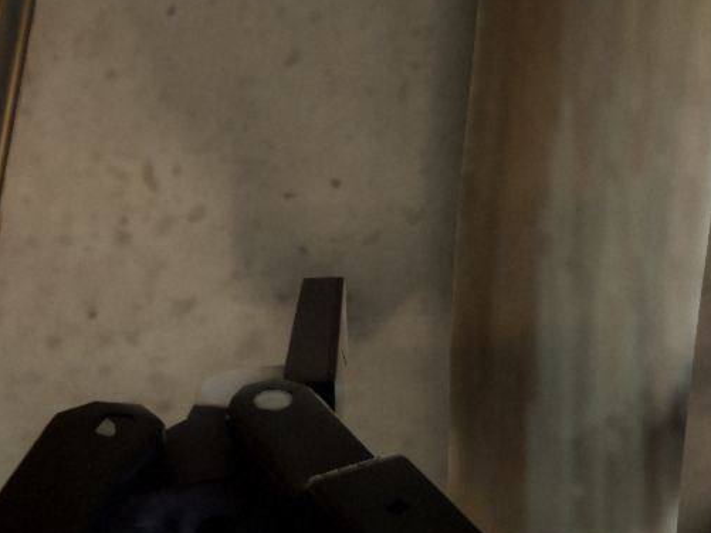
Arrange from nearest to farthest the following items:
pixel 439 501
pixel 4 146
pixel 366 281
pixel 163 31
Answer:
pixel 439 501 < pixel 163 31 < pixel 366 281 < pixel 4 146

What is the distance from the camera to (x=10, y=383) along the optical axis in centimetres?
17.4

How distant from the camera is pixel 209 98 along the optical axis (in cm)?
15.9

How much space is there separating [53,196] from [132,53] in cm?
2.7

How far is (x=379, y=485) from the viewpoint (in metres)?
0.098

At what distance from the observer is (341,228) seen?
17.1 centimetres

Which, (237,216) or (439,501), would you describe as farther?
(237,216)

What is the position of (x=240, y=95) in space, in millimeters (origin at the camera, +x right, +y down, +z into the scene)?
(-18, -27, 160)

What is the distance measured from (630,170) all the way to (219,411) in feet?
0.206

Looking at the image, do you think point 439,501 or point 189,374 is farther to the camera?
point 189,374

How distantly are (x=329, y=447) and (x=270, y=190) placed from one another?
6.6 centimetres

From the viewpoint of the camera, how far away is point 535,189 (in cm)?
13.7

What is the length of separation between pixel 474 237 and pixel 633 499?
0.047 m

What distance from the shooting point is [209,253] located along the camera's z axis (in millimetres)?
170

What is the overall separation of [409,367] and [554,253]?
5.3 centimetres

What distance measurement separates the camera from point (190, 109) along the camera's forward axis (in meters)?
0.160

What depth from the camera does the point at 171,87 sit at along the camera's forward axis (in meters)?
0.158

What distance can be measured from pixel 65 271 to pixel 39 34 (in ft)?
0.129

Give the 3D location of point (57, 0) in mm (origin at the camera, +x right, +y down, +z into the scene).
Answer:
(-45, -40, 151)

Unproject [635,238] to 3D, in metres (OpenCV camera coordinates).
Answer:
(0.038, -0.004, 0.136)

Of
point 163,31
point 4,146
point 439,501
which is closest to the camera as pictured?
point 439,501

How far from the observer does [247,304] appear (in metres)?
0.175

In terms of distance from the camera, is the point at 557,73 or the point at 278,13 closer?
the point at 557,73
